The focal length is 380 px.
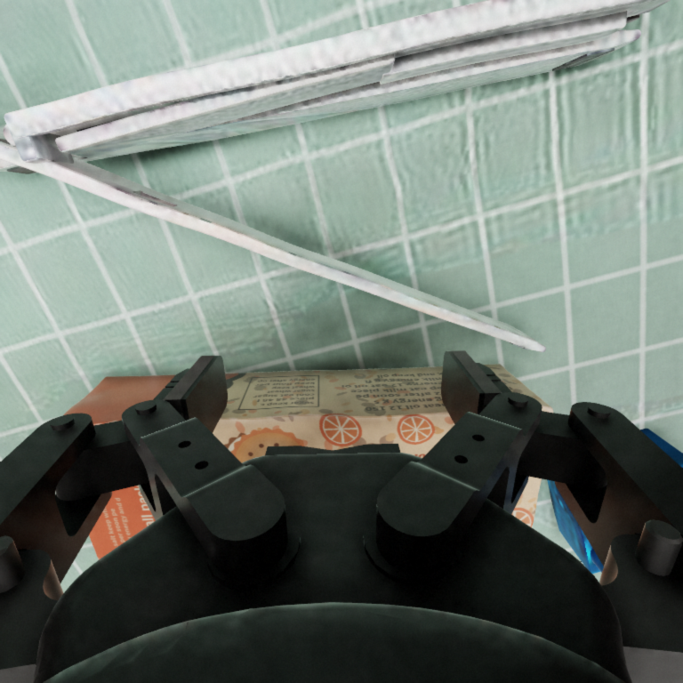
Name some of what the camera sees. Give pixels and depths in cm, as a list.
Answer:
- folding stand (519, 39): 12.7 cm

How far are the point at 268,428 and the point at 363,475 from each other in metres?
0.097

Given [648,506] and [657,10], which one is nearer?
[648,506]

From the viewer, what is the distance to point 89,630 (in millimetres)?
50

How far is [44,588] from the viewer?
0.209 ft

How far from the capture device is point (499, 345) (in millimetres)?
209

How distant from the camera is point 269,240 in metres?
0.157

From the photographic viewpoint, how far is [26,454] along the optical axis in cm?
8.4

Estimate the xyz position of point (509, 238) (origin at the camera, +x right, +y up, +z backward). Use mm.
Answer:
(85, 52, -190)

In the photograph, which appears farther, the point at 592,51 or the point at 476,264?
the point at 476,264

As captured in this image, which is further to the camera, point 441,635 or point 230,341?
point 230,341

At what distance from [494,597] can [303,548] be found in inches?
1.15

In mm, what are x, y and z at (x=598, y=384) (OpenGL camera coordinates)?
(149, -25, -218)

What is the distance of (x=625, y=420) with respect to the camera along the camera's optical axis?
94mm

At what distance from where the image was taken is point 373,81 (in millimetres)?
135

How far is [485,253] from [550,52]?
8.2 cm

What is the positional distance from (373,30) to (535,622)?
0.145 m

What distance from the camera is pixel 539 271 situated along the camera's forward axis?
0.195 metres
